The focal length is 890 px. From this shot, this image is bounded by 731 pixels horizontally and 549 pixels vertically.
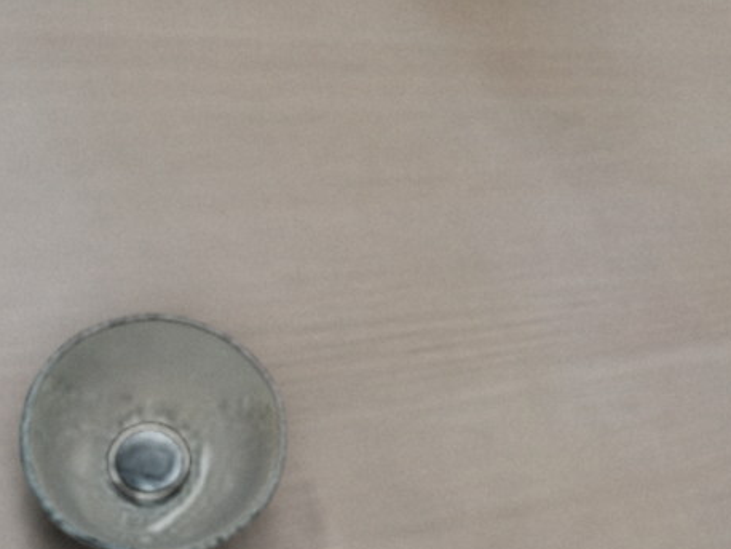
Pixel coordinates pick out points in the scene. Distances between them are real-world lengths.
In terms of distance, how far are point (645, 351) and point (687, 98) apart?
0.179 meters

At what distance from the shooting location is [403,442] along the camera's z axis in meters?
0.313

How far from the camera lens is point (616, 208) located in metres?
0.413

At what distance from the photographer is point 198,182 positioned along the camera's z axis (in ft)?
1.133

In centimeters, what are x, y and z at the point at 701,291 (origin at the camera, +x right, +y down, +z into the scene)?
(15.3, 0.8, 40.1)

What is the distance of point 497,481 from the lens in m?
0.316

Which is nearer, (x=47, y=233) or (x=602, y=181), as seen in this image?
(x=47, y=233)

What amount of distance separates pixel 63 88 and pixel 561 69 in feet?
0.812

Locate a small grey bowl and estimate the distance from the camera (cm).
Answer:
[131, 418], 27.7 cm

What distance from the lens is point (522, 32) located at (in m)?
0.464

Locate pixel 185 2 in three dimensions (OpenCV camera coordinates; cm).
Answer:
(-8.0, -12.2, 39.6)

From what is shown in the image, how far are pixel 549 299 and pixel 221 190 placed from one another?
14.2 cm

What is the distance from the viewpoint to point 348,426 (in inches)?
12.19

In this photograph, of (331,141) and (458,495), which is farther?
(331,141)

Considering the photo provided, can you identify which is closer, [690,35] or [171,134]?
[171,134]

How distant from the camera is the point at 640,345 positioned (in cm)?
37.2

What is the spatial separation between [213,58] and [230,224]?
0.087 m

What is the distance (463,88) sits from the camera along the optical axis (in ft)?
1.393
